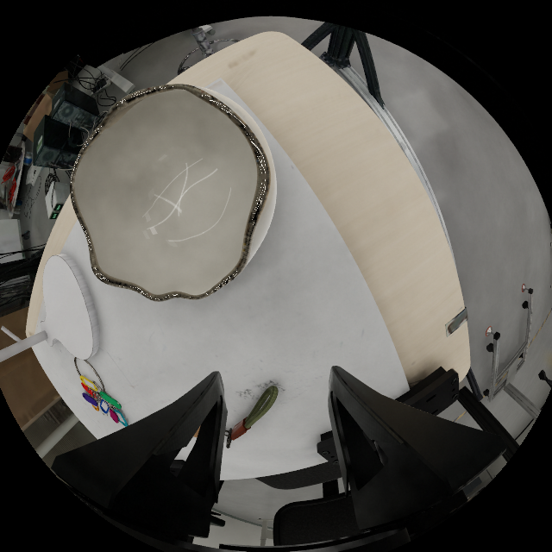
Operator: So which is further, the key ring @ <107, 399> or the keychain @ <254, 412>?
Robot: The key ring.
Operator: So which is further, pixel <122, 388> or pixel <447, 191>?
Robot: Pixel <447, 191>.
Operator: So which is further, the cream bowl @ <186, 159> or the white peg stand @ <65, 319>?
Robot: The white peg stand.
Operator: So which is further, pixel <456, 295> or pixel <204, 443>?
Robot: Pixel <456, 295>.
